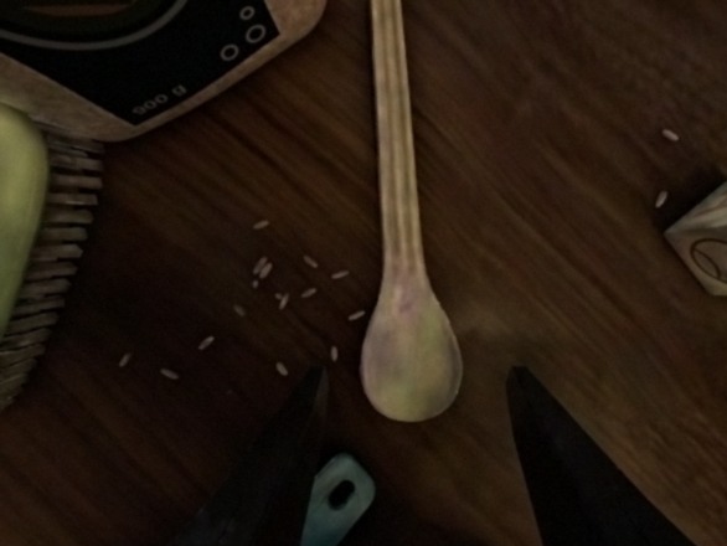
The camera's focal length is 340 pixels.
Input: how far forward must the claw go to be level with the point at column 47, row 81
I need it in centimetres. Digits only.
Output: 3.3
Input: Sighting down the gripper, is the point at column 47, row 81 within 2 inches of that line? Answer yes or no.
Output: no
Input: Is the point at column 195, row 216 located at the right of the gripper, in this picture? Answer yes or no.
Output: no
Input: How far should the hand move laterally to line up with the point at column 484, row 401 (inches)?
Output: 1.1 right
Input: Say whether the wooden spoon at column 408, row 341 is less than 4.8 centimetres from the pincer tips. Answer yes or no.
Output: yes
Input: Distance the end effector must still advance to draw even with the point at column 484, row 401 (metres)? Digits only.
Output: 0.009
